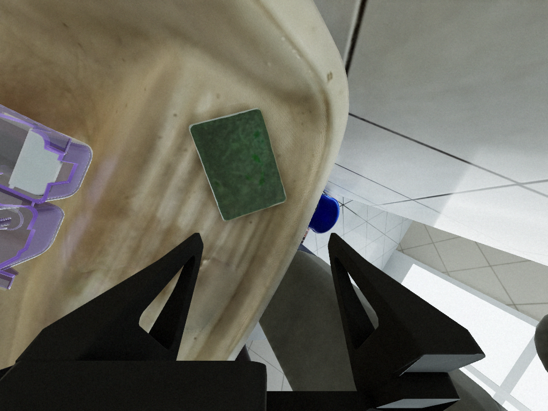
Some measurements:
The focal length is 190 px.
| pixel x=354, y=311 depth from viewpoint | 105 millimetres |
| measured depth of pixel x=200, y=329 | 242 millimetres |
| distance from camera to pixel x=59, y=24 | 220 millimetres |
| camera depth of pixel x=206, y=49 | 183 millimetres |
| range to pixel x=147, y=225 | 215 millimetres |
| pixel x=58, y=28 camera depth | 228 millimetres |
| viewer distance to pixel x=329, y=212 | 1282 millimetres |
